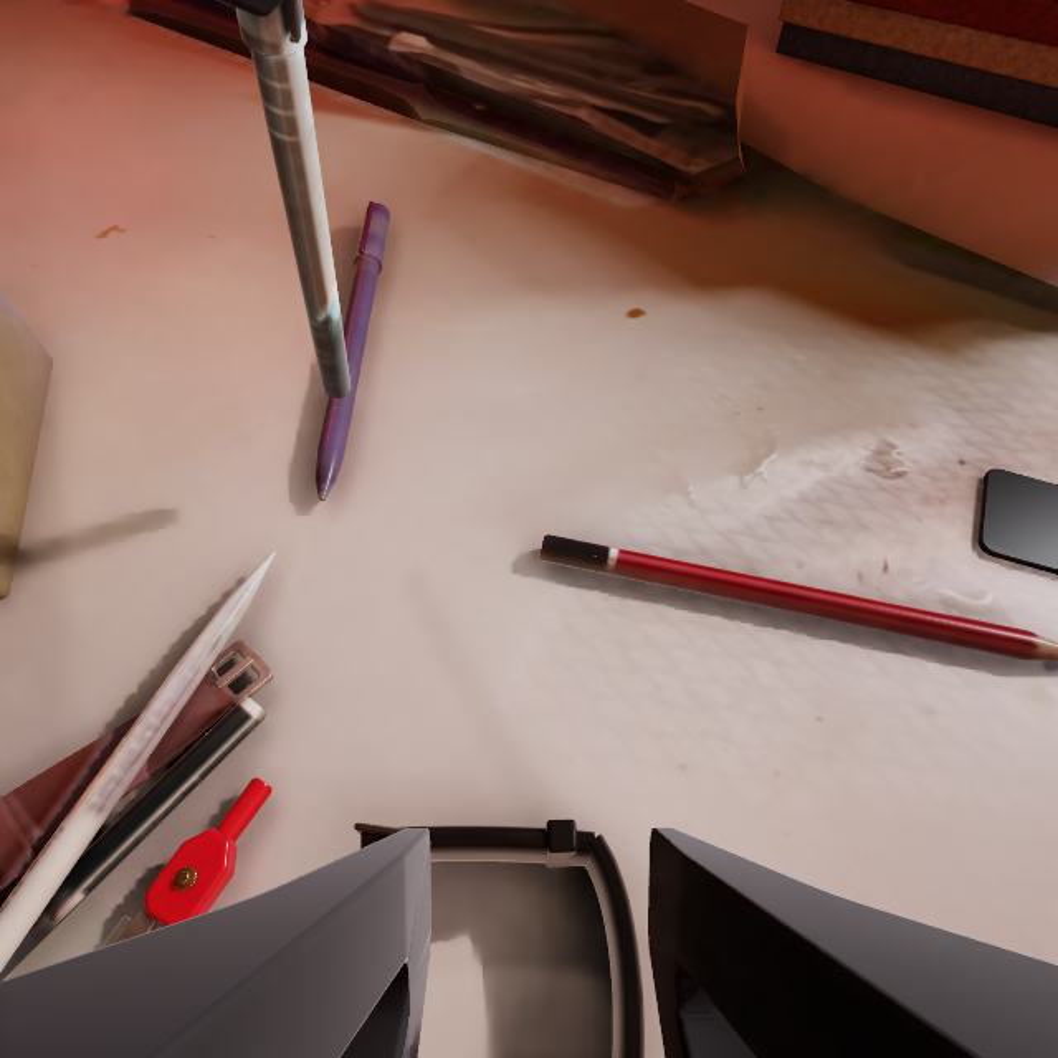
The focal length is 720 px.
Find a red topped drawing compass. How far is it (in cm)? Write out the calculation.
Pixel: (181, 895)
Edge pixels: (175, 851), (224, 888)
Span in the image = √((224 - 175)² + (888 - 851)²) = 61 px
Actual span ≈ 1.5 cm
Distance = focal length × actual span / span in the image = 720 × 1.5 / 61 = 17.7 cm
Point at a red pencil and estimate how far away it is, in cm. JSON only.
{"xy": [989, 640], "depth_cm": 21.2}
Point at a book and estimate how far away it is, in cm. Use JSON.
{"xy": [802, 12], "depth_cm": 40.8}
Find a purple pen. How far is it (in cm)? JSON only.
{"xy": [334, 420], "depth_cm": 25.5}
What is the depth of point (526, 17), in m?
0.38
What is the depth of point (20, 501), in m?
0.24
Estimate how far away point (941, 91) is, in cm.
40.2
